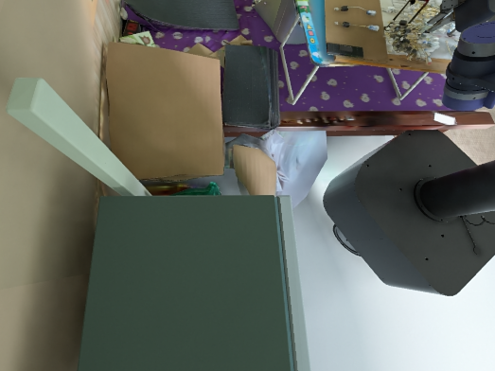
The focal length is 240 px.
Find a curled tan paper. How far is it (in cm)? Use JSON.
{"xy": [252, 159], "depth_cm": 94.4}
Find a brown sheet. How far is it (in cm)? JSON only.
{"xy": [166, 108], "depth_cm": 91.6}
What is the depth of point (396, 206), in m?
1.00
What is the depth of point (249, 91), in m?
1.00
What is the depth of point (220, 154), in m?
0.91
